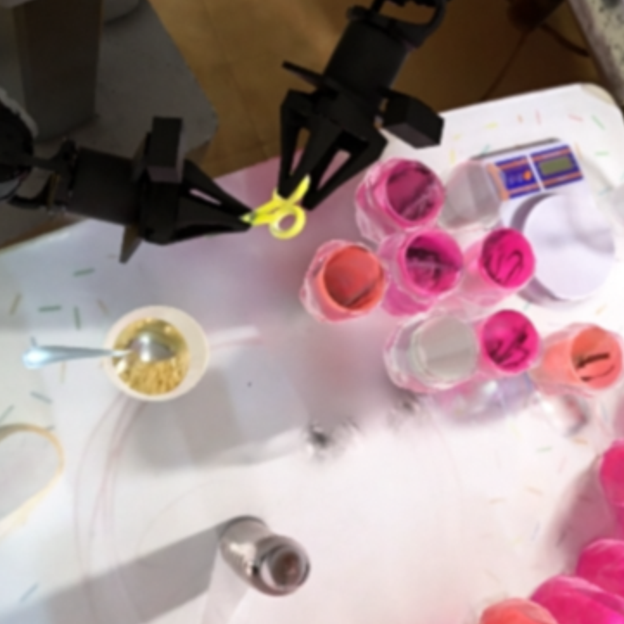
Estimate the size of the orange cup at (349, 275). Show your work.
True size ≈ 10.1 cm
Opposite edges: (327, 321), (365, 245)
Apparent size = √((365 − 327)² + (321 − 245)²) = 85 px
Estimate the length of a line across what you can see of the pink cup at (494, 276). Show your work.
True size ≈ 10.5 cm
Opposite edges: (487, 307), (506, 228)
Apparent size = √((506 − 487)² + (307 − 228)²) = 81 px
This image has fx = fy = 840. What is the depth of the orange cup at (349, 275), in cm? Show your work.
Depth = focal length × true size / apparent size = 840 × 10.1 / 85 = 99.8 cm
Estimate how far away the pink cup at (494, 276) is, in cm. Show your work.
Depth = focal length × true size / apparent size = 840 × 10.5 / 81 = 108.9 cm
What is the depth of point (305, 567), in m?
0.773
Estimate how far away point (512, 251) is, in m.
1.036
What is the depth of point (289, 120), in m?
0.696
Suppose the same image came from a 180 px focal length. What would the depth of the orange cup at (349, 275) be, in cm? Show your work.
Depth = focal length × true size / apparent size = 180 × 10.1 / 85 = 21.4 cm
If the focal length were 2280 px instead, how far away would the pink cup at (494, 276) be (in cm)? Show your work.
Depth = focal length × true size / apparent size = 2280 × 10.5 / 81 = 295.6 cm
